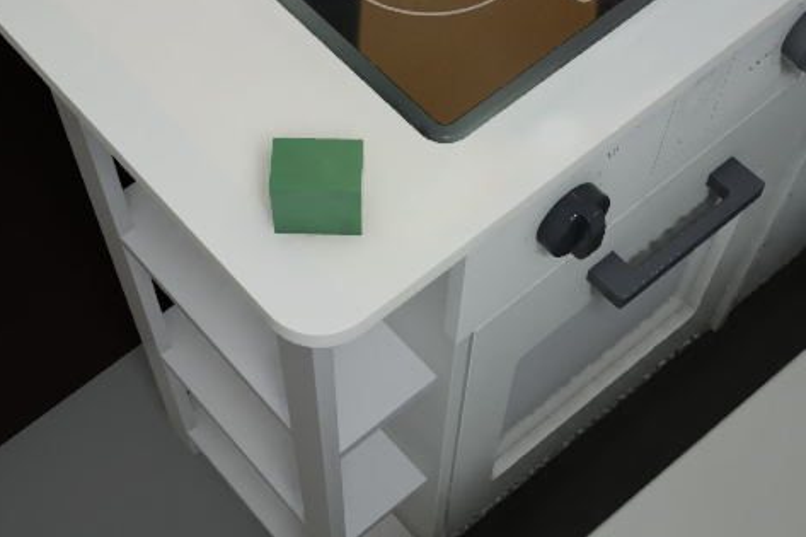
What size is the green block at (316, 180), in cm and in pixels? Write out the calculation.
Real size ~ 4.4 cm
Edge pixels: (316, 138), (316, 235)
Size in pixels = 235 - 138 = 97 px
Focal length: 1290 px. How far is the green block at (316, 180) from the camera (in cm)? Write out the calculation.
Distance = focal length * real size / size in pixels = 1290 * 4.4 / 97 = 58.5 cm
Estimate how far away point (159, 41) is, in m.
0.63
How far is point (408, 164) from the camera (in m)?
0.58
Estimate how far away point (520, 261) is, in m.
0.65
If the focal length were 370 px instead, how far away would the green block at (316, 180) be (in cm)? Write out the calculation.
Distance = focal length * real size / size in pixels = 370 * 4.4 / 97 = 16.8 cm
